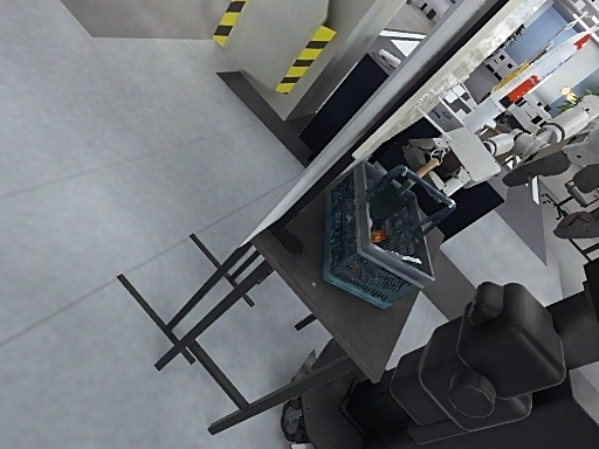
Estimate the real-world distance between pixel (104,226) and the basket located at (339,269). (Unit: metres)
Answer: 1.16
Where along the depth axis is the glue tube located at (514,90), counting from the camera in metres?
Answer: 0.55
Who's farther from the camera here, pixel (177,227) or the basket located at (339,269)?
Answer: pixel (177,227)
More than 0.9 m between the camera and pixel (70,220)? (Y/N)
Answer: Y
